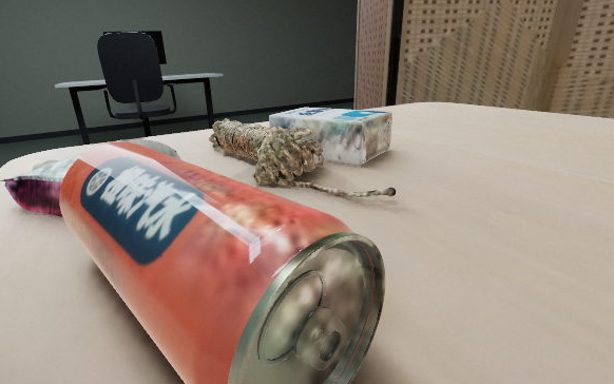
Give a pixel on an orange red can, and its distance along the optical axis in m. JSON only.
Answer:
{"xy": [283, 274], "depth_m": 0.063}

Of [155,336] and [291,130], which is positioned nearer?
[155,336]

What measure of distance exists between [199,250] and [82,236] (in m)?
0.08

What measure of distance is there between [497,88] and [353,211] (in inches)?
34.95

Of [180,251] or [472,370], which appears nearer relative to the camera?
[180,251]

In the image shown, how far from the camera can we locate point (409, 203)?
0.736 feet

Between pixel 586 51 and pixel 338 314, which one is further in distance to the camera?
pixel 586 51

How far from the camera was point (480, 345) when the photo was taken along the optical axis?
116mm

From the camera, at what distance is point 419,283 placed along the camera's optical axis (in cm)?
14.6

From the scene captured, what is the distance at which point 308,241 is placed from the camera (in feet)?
0.23

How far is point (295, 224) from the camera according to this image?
0.07 m

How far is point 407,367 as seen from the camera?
0.11 meters

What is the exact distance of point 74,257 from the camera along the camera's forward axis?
163mm

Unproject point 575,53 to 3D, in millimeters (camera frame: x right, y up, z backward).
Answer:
(696, 363, -949)

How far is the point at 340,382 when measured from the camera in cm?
9.4

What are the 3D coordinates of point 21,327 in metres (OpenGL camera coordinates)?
(-0.110, -0.052, -0.118)

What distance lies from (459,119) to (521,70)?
1.975 feet

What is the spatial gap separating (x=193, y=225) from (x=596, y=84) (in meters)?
1.21
